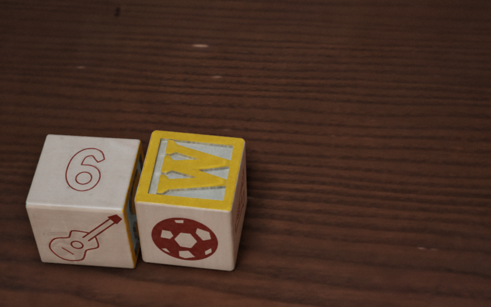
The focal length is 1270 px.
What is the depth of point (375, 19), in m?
0.470
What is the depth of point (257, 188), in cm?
41.8
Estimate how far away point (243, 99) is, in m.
0.446
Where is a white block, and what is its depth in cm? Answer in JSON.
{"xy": [87, 201], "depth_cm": 38.0}
